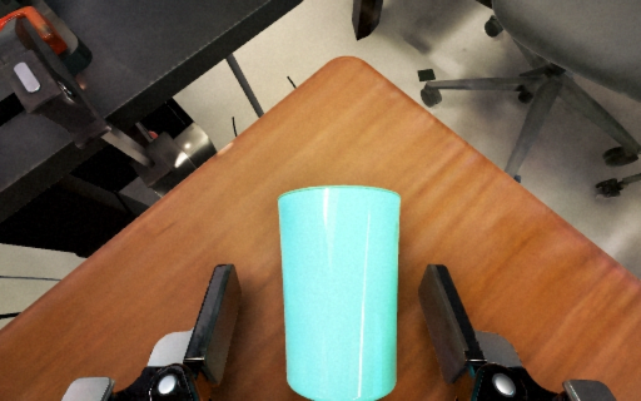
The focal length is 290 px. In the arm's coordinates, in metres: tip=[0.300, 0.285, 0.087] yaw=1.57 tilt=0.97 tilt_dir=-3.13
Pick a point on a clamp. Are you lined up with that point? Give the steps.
Clamp: pixel (36, 73)
Where the gripper would land if lowered vertically: (329, 258)
Gap right in the image ≈ -0.127 m
Gap up in the image ≈ 0.078 m
Image right, in the arm's axes = (cos(yaw), sin(yaw)) = (cos(1.57), sin(1.57)) = (0.001, 1.000)
Image up, in the arm's axes = (-sin(yaw), cos(yaw)) = (-1.000, 0.001)
Move = gap right × image right + gap up × image up = -0.127 × (0.001, 1.000) + 0.078 × (-1.000, 0.001) = (-0.078, -0.127) m
Goal = tip + move = (0.300, 0.285) + (-0.078, -0.127) = (0.222, 0.158) m
Distance to move = √((-0.078)² + (-0.127)²) = 0.149 m
Lined up (within 0.02 m)? 0.149 ≥ 0.02, so no
